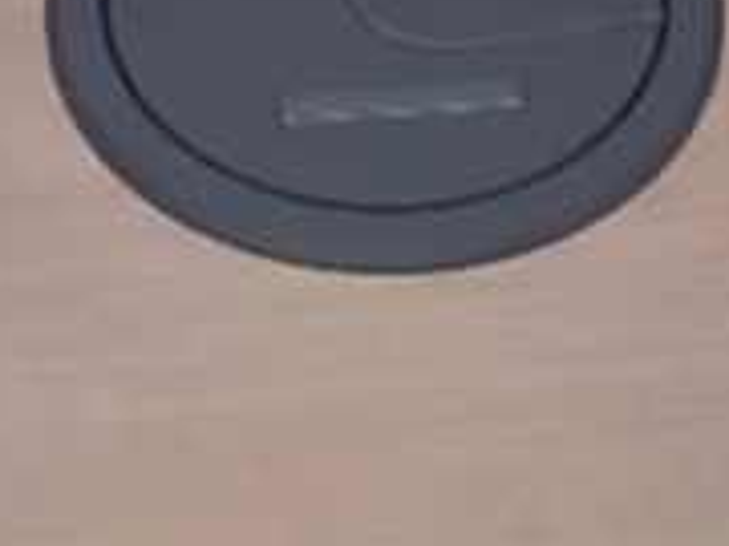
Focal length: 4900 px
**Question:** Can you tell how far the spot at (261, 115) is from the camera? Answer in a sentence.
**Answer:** From where the picture was taken, the spot at (261, 115) is about 34.4cm away.

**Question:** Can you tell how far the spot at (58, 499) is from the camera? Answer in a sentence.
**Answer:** From where the picture was taken, the spot at (58, 499) is about 32.6cm away.

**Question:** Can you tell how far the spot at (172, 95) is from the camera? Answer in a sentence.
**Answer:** From where the picture was taken, the spot at (172, 95) is about 34.6cm away.

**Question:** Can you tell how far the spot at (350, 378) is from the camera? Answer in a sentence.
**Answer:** From where the picture was taken, the spot at (350, 378) is about 33.2cm away.

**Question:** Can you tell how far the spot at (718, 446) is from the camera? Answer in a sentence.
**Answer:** From where the picture was taken, the spot at (718, 446) is about 32.9cm away.

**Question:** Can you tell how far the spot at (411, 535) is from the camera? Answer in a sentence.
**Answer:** From where the picture was taken, the spot at (411, 535) is about 32.4cm away.

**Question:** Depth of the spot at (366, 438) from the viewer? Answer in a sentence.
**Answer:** The distance between the lens and the spot at (366, 438) is 32.9cm.

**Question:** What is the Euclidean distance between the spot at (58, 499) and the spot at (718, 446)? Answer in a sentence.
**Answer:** From the spot at (58, 499) to the spot at (718, 446) it is 4.4cm.

